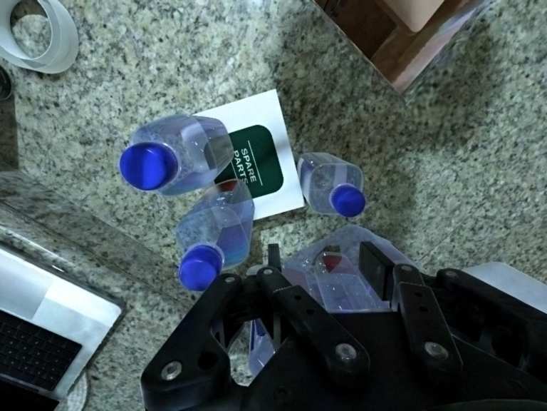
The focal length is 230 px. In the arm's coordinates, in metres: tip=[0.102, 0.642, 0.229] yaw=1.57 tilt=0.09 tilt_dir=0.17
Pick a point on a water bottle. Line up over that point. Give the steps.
Water bottle: pixel (323, 185)
Spot straight below the gripper: (291, 188)
Gap right in the image ≈ 0.026 m
Gap up in the image ≈ 0.024 m
Image right, in the arm's axes = (cos(yaw), sin(yaw)) = (cos(1.57), sin(1.57)) = (0.001, 1.000)
Image up, in the arm's axes = (-sin(yaw), cos(yaw)) = (-1.000, 0.001)
Move = gap right × image right + gap up × image up = 0.026 × (0.001, 1.000) + 0.024 × (-1.000, 0.001) = (-0.024, 0.026) m
Goal = tip + move = (0.102, 0.642) + (-0.024, 0.026) = (0.078, 0.668) m
Length of the move = √((-0.024)² + 0.026²) = 0.035 m
Lined up to begin with (within 0.02 m)? 0.035 ≥ 0.02, so no
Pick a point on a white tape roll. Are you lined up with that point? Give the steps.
White tape roll: pixel (64, 46)
Spot straight below the gripper: (291, 188)
Gap right in the image ≈ -0.297 m
Gap up in the image ≈ 0.189 m
Image right, in the arm's axes = (cos(yaw), sin(yaw)) = (cos(1.57), sin(1.57)) = (0.001, 1.000)
Image up, in the arm's axes = (-sin(yaw), cos(yaw)) = (-1.000, 0.001)
Move = gap right × image right + gap up × image up = -0.297 × (0.001, 1.000) + 0.189 × (-1.000, 0.001) = (-0.189, -0.297) m
Goal = tip + move = (0.102, 0.642) + (-0.189, -0.297) = (-0.087, 0.345) m
Length of the move = √((-0.189)² + (-0.297)²) = 0.352 m
Lined up (within 0.02 m)? 0.352 ≥ 0.02, so no
